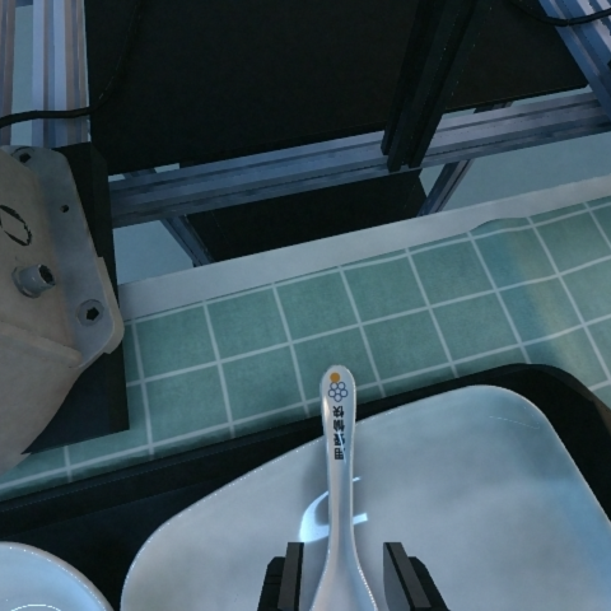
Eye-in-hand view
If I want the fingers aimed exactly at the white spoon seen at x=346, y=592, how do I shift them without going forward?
Right 0.5 cm, then down 3.5 cm
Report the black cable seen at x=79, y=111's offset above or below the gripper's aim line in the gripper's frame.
Up 29.3 cm
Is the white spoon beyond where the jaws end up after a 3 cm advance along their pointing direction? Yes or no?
Yes
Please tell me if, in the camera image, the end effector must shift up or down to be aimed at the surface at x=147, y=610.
Down
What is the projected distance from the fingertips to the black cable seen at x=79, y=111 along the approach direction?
13.3 cm
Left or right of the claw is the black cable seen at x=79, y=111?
Left
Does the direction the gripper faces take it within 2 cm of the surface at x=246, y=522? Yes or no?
No
